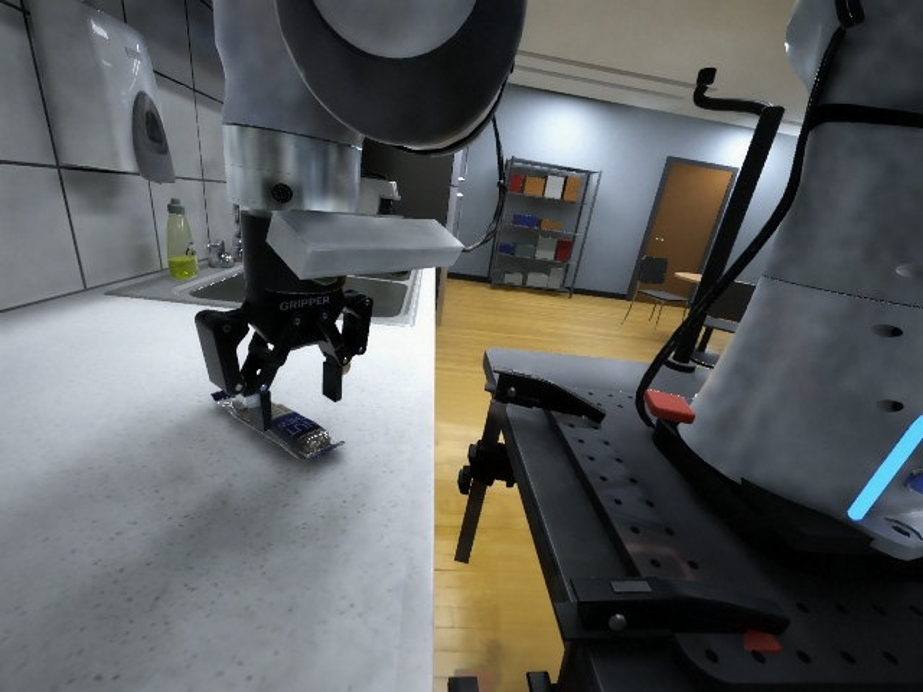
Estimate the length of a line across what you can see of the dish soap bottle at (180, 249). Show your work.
Real size ≈ 13.2 cm
Edge pixels: (174, 213), (185, 279)
Size in pixels = √((185 - 174)² + (279 - 213)²) = 67 px
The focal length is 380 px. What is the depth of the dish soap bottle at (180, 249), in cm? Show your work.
Distance from the camera = focal length × real size / size in pixels = 380 × 13.2 / 67 = 74.9 cm
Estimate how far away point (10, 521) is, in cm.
24.8
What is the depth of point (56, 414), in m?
0.353
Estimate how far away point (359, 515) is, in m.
0.291
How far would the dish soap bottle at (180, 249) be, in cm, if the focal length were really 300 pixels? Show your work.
Distance from the camera = focal length × real size / size in pixels = 300 × 13.2 / 67 = 59.1 cm
